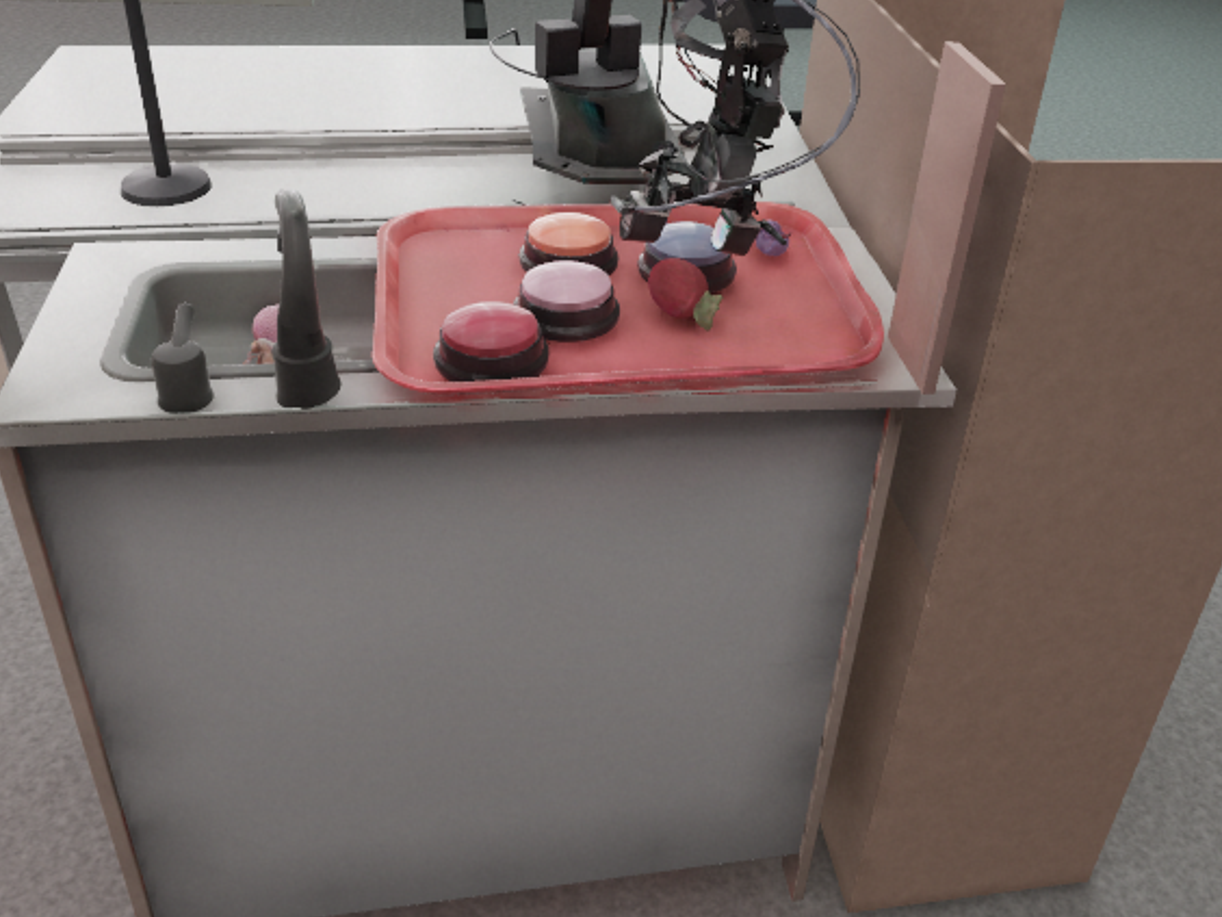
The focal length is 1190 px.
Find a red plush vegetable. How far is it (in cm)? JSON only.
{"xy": [674, 298], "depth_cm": 98.7}
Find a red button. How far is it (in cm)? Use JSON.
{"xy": [466, 339], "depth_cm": 89.4}
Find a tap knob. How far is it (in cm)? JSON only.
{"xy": [176, 356], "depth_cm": 84.5}
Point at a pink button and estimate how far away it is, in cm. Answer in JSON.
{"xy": [581, 293], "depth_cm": 96.2}
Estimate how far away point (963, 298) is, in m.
0.98
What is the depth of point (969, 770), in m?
1.25
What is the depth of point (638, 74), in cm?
116.8
